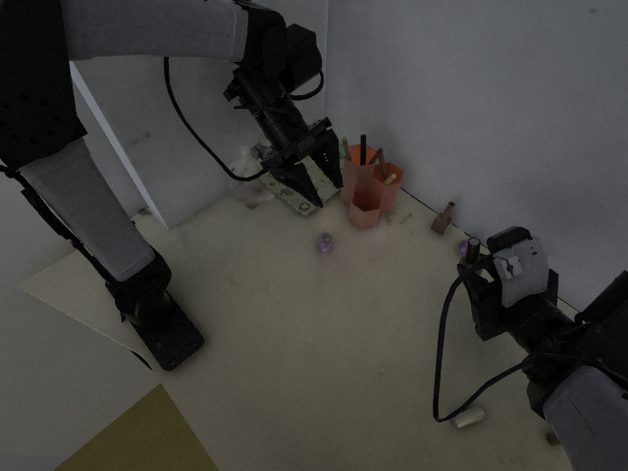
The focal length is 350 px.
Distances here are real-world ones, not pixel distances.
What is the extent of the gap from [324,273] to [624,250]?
43.4 cm

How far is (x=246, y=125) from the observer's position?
0.644 m

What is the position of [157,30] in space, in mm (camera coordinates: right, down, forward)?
(-136, -178, 303)

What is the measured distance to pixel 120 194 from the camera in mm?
637

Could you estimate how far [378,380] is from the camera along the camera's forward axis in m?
0.522

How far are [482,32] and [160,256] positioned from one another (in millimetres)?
507

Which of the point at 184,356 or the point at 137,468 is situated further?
the point at 137,468

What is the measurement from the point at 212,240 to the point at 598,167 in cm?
60.0

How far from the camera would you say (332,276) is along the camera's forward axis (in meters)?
0.620

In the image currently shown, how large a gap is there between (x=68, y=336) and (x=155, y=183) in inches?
17.66

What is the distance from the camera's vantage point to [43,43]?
0.233 m

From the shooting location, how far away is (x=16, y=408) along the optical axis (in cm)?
78.9

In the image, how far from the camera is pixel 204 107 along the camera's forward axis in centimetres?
55.8

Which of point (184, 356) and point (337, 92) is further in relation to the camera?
point (337, 92)

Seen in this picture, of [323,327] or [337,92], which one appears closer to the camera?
[323,327]

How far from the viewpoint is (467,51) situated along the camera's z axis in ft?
1.568

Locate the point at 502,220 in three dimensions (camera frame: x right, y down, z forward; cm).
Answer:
(32.2, -2.6, 59.6)

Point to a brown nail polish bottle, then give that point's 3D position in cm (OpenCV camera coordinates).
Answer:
(440,226), at (23.7, -1.8, 65.6)
